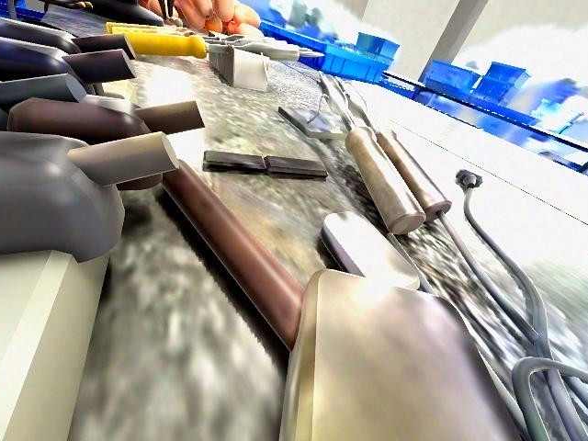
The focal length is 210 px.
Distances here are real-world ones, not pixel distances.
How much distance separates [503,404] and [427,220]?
0.14 m

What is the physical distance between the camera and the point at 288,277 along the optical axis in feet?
0.29

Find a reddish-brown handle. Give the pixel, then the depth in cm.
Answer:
(216, 216), 10.5 cm

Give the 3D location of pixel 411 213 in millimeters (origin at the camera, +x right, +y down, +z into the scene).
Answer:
(79, -5, 141)

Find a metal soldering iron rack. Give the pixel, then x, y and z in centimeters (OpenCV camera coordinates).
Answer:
[251,73], at (-7.0, -24.9, 36.0)

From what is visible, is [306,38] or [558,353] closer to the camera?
[558,353]

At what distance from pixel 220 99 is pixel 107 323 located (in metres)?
0.30

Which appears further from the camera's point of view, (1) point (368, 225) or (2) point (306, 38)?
(2) point (306, 38)

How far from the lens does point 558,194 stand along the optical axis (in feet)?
1.21

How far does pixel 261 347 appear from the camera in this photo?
84mm

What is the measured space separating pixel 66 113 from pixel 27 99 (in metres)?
0.01

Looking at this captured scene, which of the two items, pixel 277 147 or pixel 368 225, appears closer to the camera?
pixel 368 225

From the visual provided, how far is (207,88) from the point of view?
318 mm

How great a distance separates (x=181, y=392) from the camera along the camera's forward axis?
0.230 feet

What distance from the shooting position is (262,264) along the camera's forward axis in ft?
0.30

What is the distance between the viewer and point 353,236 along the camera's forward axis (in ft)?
0.39

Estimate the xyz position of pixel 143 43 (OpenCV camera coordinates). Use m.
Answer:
(-0.226, -0.269, 0.330)

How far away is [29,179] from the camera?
0.05 metres
